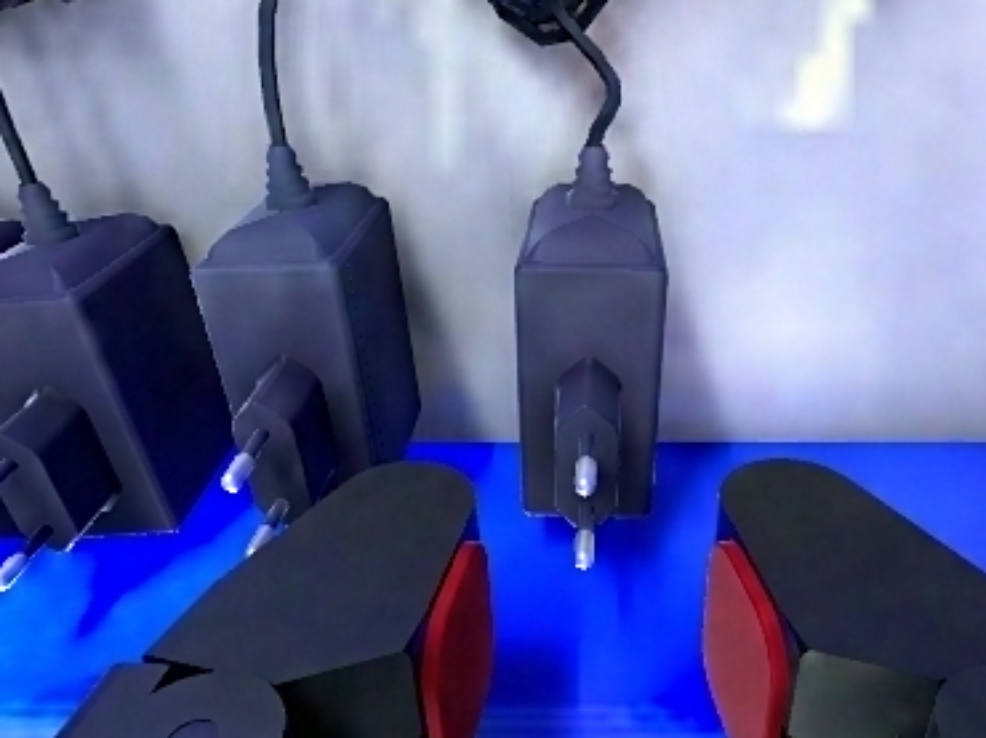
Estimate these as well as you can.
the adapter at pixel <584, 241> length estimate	3.6 inches
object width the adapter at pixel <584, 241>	1.3 inches
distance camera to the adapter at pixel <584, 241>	7.0 inches
